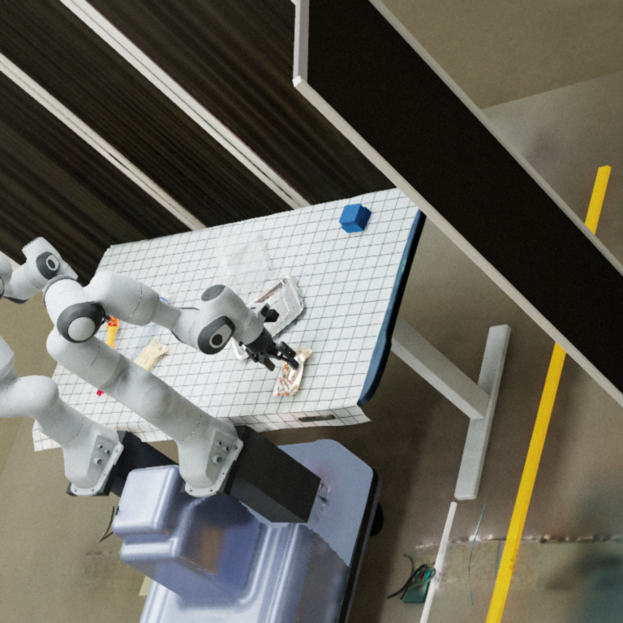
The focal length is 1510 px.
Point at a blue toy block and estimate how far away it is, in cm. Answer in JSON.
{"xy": [362, 214], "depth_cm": 429.0}
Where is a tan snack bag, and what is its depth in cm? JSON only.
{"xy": [149, 361], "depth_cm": 457.8}
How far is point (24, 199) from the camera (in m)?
5.219
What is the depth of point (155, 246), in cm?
494.5
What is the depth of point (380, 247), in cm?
421.7
